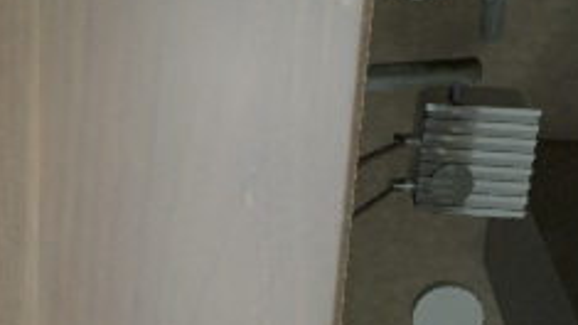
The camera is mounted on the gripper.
pixel (530, 67) depth value: 54.4 inches.
pixel (291, 77) depth value: 18.2 inches.
pixel (544, 296) depth value: 46.3 inches.
pixel (227, 1) depth value: 17.7 inches.
pixel (343, 65) depth value: 18.1 inches.
pixel (502, 43) depth value: 54.0 inches.
